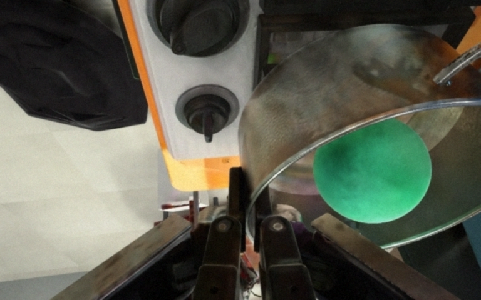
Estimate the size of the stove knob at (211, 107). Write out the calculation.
Actual span ≈ 3.3 cm
Endpoints: (192, 128), (222, 97)
Span in pixels = √((222 − 192)² + (128 − 97)²) = 43 px
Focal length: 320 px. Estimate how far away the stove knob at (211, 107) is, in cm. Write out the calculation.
Distance = focal length × actual span ÷ span in pixels = 320 × 3.3 ÷ 43 = 24.6 cm
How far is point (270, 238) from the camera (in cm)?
11.2
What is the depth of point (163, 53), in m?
0.21
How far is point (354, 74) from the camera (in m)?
0.12
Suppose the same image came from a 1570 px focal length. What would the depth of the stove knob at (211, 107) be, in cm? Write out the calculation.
Distance = focal length × actual span ÷ span in pixels = 1570 × 3.3 ÷ 43 = 120.5 cm
